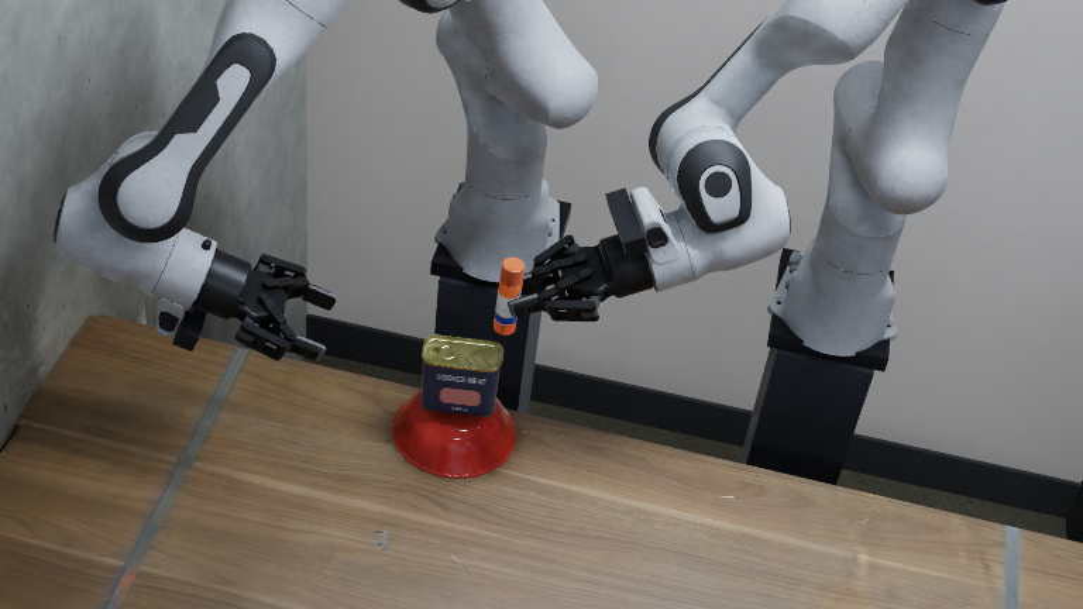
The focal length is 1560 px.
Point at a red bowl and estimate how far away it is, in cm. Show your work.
Pixel: (449, 441)
Edge pixels: (392, 429), (515, 442)
Apparent span = √((515 − 392)² + (442 − 429)²) = 124 px
Physical span ≈ 16.2 cm
Depth = focal length × physical span / apparent span = 1560 × 16.2 / 124 = 203.8 cm
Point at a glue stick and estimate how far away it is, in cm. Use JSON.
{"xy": [504, 292], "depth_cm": 185.1}
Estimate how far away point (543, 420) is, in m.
2.081
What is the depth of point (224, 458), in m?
1.975
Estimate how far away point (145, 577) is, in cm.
182.7
